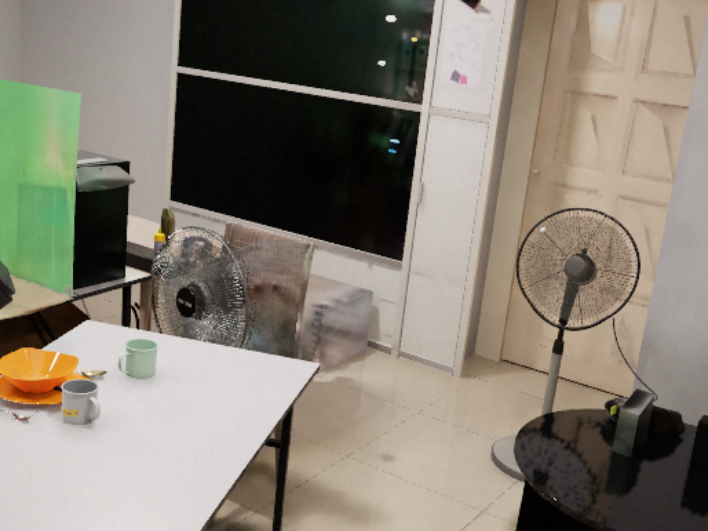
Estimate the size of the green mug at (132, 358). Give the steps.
Actual span: about 10.3 cm
Opposite edges: (119, 357), (156, 360)
Apparent span = sqrt((156 - 119)^2 + (360 - 357)^2) = 37 px
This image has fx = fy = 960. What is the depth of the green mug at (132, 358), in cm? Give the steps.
Distance = focal length * actual span / apparent span = 960 * 10.3 / 37 = 267.2 cm
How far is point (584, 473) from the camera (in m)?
2.90
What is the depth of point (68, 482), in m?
2.00
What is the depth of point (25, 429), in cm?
221.4
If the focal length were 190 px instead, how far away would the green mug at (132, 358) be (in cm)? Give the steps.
Distance = focal length * actual span / apparent span = 190 * 10.3 / 37 = 52.9 cm
